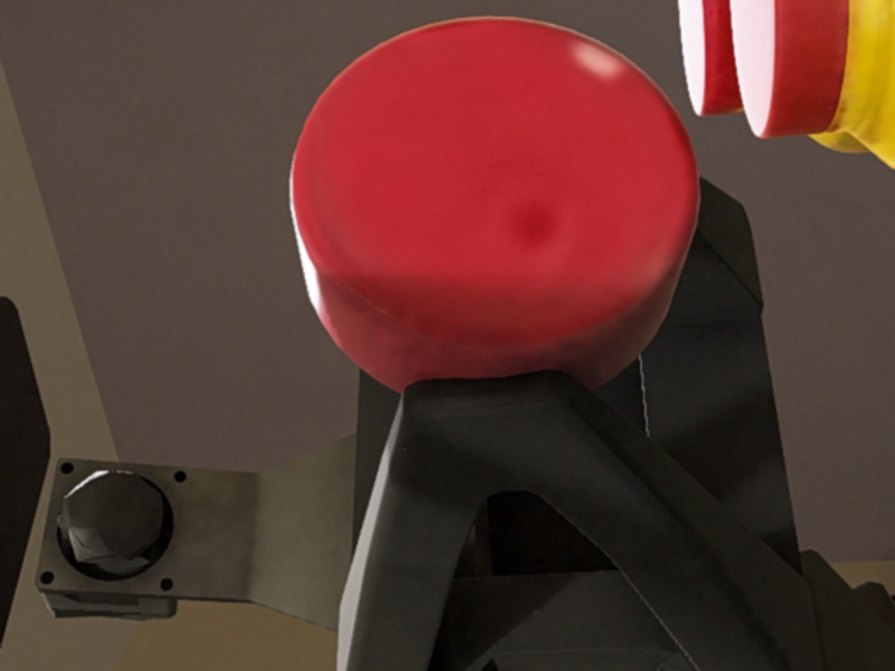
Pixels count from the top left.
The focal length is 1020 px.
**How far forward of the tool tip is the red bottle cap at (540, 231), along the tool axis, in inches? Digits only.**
0.7

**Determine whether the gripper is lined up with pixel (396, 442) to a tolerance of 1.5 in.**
yes

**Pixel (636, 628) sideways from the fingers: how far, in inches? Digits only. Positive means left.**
-0.8

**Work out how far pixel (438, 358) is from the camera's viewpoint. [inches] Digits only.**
3.4

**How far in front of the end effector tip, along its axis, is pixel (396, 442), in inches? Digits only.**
0.4

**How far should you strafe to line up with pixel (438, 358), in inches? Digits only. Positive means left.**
+0.2

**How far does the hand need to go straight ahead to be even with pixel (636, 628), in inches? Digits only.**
1.1

